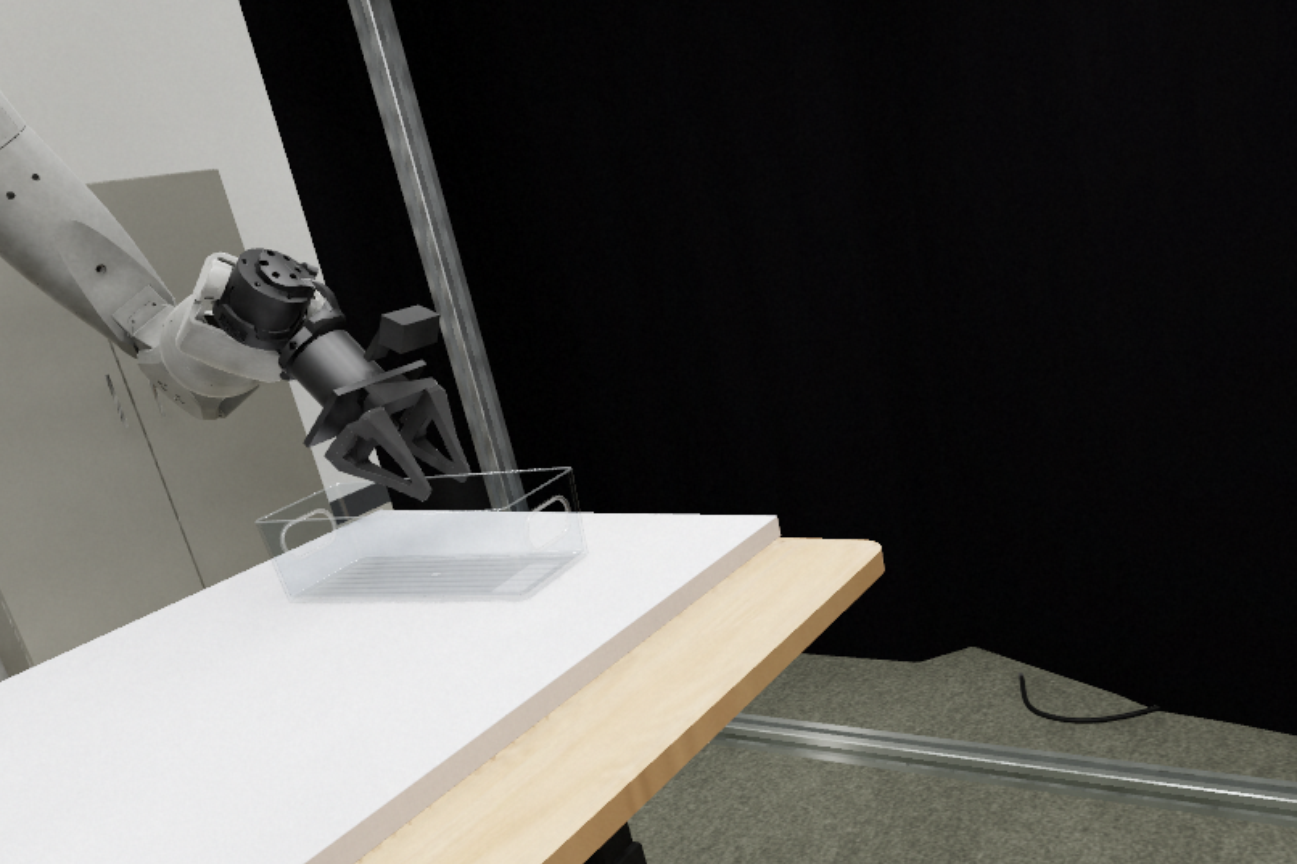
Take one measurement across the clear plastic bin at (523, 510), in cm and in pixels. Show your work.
Real size ≈ 26.3 cm
Opposite edges: (267, 553), (583, 531)
Size in pixels = sqrt((583 - 267)^2 + (553 - 531)^2) = 317 px
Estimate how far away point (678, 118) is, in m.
1.860
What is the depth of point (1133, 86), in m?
1.419
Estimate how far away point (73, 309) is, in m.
1.172
